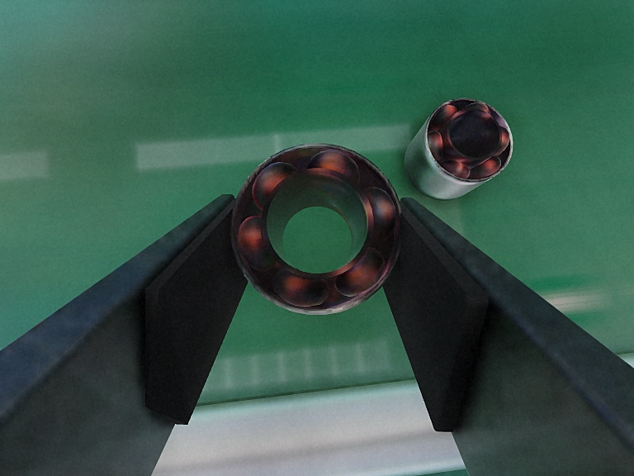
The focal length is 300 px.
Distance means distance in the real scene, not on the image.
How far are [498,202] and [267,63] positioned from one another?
16.5 cm

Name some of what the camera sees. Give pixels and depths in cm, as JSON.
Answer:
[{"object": "stator", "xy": [378, 227], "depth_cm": 7.8}]

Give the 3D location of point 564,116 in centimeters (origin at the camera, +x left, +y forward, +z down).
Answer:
(-15.7, 19.3, -7.7)

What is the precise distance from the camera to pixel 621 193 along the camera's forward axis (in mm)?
185

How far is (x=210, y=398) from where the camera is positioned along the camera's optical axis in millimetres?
157

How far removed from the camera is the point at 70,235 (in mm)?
168

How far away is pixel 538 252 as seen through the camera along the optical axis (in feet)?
0.581

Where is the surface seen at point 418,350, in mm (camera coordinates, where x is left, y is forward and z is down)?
(-21, 62, 23)

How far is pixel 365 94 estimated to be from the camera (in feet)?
0.623

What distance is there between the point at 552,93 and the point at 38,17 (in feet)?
1.079

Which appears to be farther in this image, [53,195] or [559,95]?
[559,95]

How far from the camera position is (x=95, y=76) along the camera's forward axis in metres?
0.185

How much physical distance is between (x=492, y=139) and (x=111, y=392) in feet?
0.577

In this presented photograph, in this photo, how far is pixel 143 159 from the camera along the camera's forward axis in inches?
6.98

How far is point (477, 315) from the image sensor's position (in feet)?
0.143

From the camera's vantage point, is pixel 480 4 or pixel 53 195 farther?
pixel 480 4

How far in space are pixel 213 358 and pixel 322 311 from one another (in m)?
0.027
